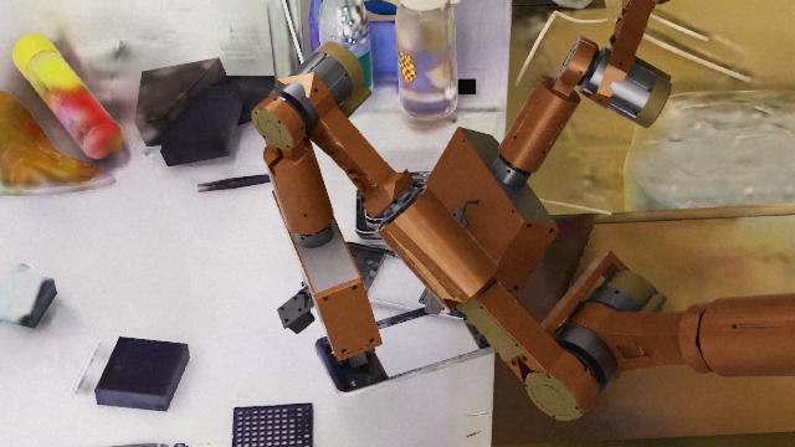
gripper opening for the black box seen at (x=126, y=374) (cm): 8
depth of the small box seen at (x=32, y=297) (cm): 194
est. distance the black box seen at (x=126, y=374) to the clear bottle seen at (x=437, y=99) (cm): 53
